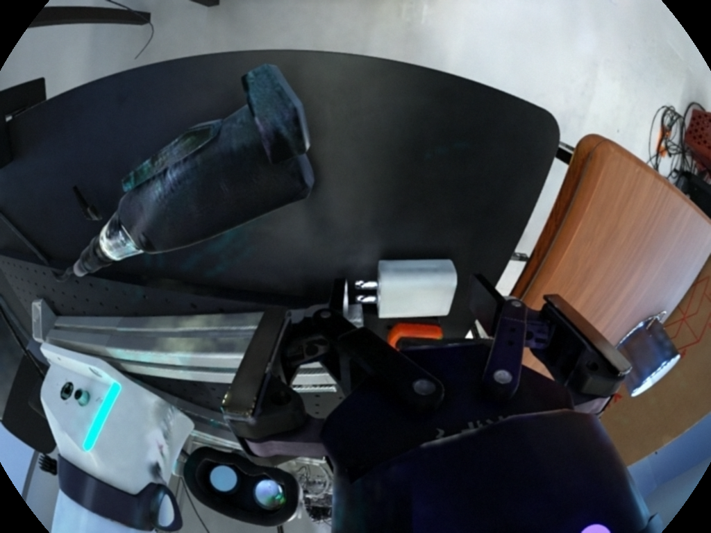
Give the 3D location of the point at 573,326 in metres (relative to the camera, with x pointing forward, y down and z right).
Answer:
(0.091, 0.025, 0.092)

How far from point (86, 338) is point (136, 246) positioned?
16.8 centimetres

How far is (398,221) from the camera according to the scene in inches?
6.39

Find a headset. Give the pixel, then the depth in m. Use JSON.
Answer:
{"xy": [229, 477], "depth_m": 0.327}

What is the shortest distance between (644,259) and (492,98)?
21.2cm

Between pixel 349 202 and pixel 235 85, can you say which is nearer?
pixel 235 85

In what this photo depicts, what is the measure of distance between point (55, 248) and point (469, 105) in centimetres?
37.9

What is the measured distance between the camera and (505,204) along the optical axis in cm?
15.3

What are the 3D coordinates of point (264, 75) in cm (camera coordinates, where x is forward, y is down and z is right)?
(7.8, -6.6, -3.2)

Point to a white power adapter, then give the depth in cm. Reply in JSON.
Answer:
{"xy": [404, 293], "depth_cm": 16.6}

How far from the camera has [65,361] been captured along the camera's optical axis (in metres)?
0.170

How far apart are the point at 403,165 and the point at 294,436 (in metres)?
0.133

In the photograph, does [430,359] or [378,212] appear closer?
[430,359]

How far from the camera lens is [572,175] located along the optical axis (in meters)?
0.136

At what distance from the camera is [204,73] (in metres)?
0.105

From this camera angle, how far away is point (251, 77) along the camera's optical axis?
0.256ft

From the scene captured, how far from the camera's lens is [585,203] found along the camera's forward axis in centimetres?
13.0

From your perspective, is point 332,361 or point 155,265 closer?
point 332,361

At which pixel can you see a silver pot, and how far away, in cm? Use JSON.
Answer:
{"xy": [659, 357], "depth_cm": 17.6}

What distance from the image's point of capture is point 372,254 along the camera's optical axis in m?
0.177
